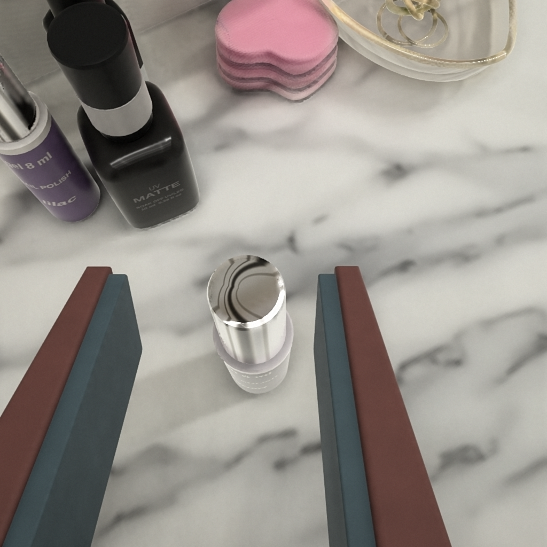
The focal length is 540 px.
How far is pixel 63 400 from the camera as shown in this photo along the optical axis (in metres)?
0.07

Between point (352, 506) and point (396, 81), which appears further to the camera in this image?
point (396, 81)

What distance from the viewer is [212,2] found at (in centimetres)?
23.4

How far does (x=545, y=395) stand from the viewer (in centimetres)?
18.1

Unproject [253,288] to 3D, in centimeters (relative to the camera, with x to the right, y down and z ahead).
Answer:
(-0.4, 0.3, 10.1)

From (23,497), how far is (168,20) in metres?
0.22

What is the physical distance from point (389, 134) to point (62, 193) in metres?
0.12

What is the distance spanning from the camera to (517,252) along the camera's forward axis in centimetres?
19.7

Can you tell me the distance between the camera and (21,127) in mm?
149

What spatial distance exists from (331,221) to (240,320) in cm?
11.0

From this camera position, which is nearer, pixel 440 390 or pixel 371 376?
pixel 371 376

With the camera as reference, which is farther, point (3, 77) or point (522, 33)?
point (522, 33)

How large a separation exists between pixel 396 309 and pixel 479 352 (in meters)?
0.03

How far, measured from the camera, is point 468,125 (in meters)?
0.21

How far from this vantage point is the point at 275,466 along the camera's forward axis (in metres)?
0.17

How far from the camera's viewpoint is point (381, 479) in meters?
0.06

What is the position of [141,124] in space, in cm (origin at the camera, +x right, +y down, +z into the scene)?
(-3.8, -4.3, 15.6)
